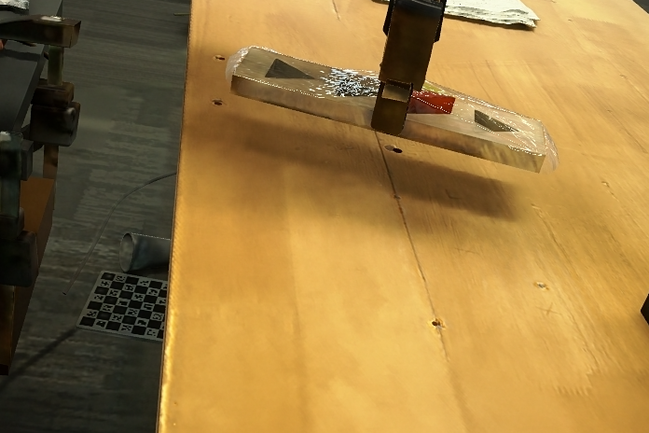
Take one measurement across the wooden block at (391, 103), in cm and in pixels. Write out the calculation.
Physical span ≈ 22.9 cm
Edge pixels: (228, 60), (556, 147)
Span in the image = sqrt((556 - 228)^2 + (147 - 60)^2) = 339 px
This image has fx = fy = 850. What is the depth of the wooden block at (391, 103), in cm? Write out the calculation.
Distance = focal length * physical span / span in the image = 850 * 22.9 / 339 = 57.4 cm
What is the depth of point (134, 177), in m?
2.110
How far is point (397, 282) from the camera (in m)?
0.492
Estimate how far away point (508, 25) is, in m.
0.959
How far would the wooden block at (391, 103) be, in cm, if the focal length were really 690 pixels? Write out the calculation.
Distance = focal length * physical span / span in the image = 690 * 22.9 / 339 = 46.6 cm
